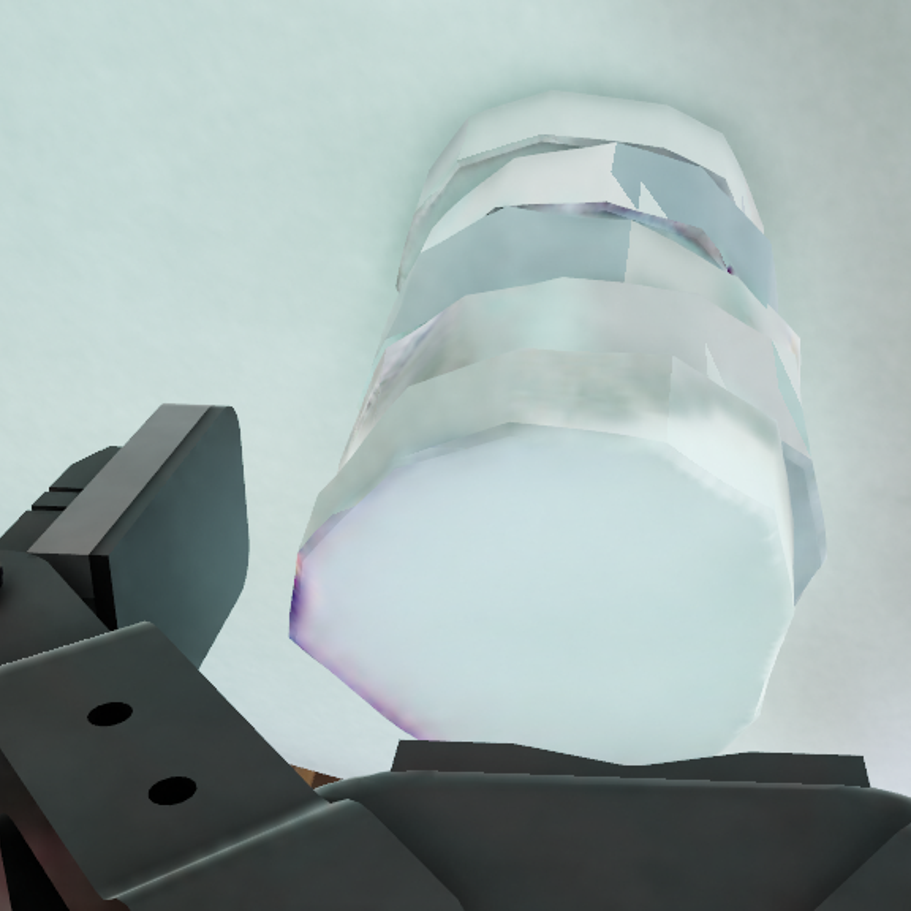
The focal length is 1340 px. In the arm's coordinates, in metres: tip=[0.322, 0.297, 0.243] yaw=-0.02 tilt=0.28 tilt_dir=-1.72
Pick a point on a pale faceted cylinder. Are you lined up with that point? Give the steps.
Pale faceted cylinder: at (701, 214)
Going straight down, the gripper lands at: (676, 2)
Offset right in the picture: about 0.007 m
Offset up in the picture: about -0.024 m
Picture right, in the arm's axes = (cos(yaw), sin(yaw)) = (cos(-0.02), sin(-0.02)) = (1.000, -0.020)
Picture up, in the arm's axes = (-sin(yaw), cos(yaw)) = (0.020, 1.000)
Move = offset right * picture right + offset up * picture up = 0.007 * (1.000, -0.020) + (-0.024) * (0.020, 1.000) = (0.007, -0.024) m
Target = tip + move = (0.322, 0.297) + (0.007, -0.024) = (0.329, 0.273) m
Length of the move = sqrt(0.007^2 + (-0.024)^2) = 0.025 m
Lined up (within 0.02 m)? 0.025 >= 0.02, so no
